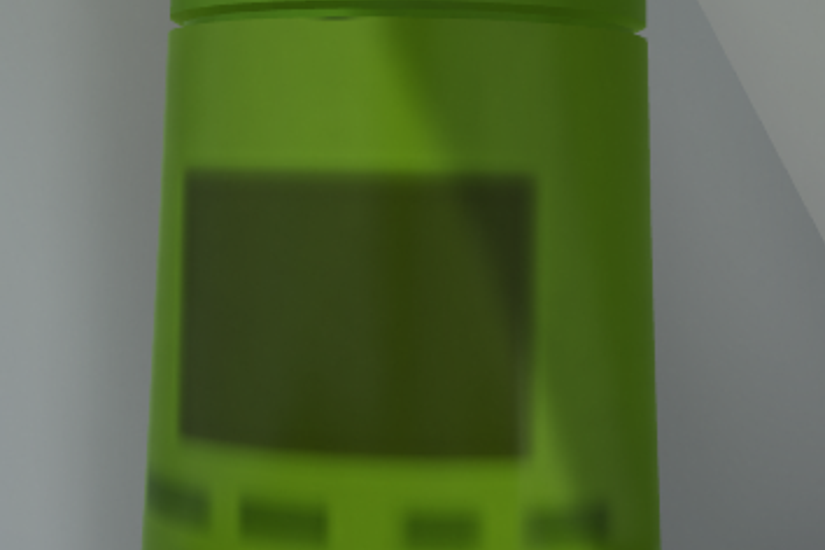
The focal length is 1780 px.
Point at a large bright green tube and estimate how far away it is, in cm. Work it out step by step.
Position in the image: (420, 413)
Edge pixels: (149, 386), (654, 386)
Span in the image = 654 - 149 = 505 px
Physical span ≈ 2.9 cm
Depth = focal length * physical span / span in the image = 1780 * 2.9 / 505 = 10.2 cm
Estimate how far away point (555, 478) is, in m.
0.097
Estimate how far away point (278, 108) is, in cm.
9.7
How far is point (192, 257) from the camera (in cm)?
10.1
